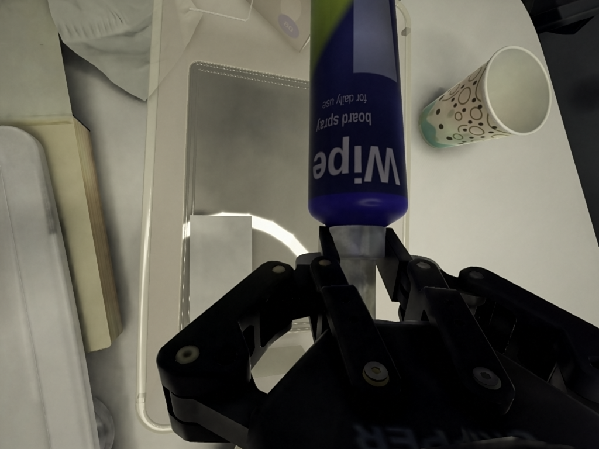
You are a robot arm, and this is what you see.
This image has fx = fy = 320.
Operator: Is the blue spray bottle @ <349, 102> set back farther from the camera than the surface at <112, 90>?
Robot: no
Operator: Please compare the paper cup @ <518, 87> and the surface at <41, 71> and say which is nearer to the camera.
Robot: the surface at <41, 71>
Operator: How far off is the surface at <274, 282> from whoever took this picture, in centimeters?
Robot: 11.3 cm
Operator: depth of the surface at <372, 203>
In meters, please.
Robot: 0.140 m
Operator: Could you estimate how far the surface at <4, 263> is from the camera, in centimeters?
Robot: 22.9 cm
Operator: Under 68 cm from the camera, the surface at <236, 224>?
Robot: yes
